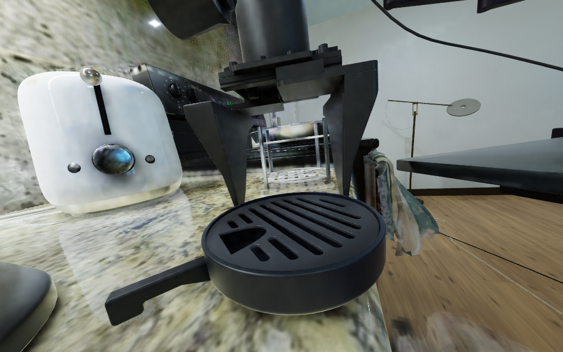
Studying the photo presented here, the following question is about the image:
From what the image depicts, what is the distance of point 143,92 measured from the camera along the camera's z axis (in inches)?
11.09

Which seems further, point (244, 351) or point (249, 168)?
point (249, 168)

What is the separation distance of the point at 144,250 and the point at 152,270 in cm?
3.6

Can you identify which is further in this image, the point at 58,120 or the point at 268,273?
the point at 58,120

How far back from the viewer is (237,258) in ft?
0.220

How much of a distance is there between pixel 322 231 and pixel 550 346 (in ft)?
4.719

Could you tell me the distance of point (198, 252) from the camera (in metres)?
0.124

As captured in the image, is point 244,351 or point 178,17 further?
point 178,17

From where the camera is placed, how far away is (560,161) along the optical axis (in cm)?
18.8

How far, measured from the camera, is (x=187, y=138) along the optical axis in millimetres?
644

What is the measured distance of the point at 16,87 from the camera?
0.352m

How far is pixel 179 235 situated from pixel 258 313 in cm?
11.3

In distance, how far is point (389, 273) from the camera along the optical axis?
1.218m

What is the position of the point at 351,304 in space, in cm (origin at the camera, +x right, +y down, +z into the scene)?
(2.8, 5.2, 7.3)

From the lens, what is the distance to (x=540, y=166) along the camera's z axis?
180 mm

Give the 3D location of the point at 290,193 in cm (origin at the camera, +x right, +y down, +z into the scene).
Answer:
(0.7, 1.4, 14.0)

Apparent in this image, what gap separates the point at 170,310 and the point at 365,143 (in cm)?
39.4
